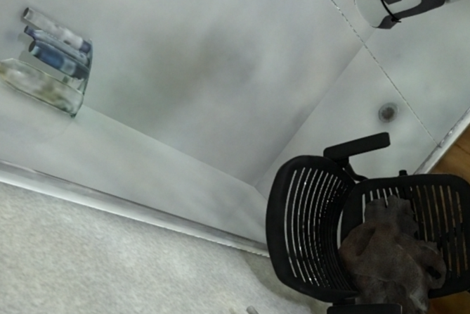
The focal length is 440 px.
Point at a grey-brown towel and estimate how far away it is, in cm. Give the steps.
Position in the image: (379, 245)
Endpoints: (352, 280), (419, 258)
Apparent size = sqrt((419 - 352)**2 + (280 - 258)**2) = 71 px
True size ~ 23.5 cm
Distance = focal length * true size / apparent size = 440 * 23.5 / 71 = 145.6 cm
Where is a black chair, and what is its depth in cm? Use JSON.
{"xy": [276, 245], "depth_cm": 130.2}
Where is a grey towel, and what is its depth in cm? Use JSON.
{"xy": [405, 209], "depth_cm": 151.6}
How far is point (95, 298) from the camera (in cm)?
77.3
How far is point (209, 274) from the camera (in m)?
1.16
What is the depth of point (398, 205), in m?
1.51
